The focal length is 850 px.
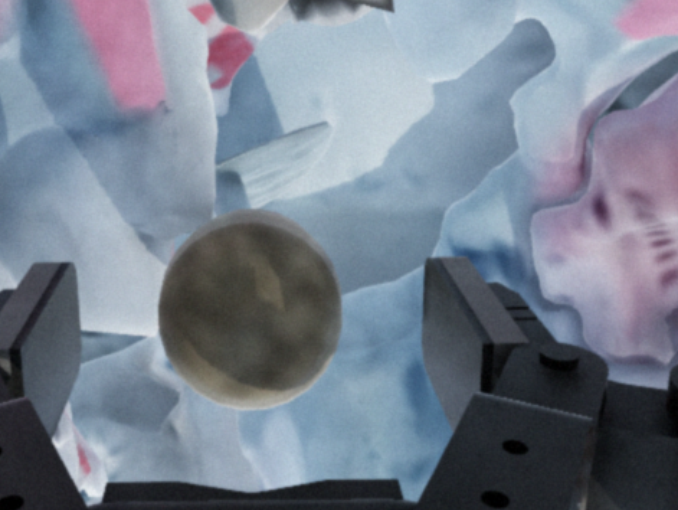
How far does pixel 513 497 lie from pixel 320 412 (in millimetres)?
308

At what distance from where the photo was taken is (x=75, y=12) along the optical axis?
0.545 feet

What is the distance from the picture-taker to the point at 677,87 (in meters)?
0.318

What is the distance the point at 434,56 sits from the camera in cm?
29.1

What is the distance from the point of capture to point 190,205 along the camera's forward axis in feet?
0.616

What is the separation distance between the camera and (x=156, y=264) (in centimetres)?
19.5

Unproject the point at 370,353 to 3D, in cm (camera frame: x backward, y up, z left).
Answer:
(-39.2, -4.3, -1.3)

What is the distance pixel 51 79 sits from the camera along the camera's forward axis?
0.568 ft

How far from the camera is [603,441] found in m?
0.113

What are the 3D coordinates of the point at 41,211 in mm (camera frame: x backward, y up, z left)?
(-196, 10, 71)

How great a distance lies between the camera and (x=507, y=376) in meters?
0.112

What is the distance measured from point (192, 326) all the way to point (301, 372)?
0.68 inches

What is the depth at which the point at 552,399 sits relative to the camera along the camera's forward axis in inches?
4.23

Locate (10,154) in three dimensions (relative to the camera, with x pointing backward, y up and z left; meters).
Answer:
(-0.190, 0.023, 0.077)

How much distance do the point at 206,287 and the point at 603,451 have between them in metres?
0.055

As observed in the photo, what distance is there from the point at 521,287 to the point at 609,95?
0.284ft

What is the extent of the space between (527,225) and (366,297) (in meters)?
0.098
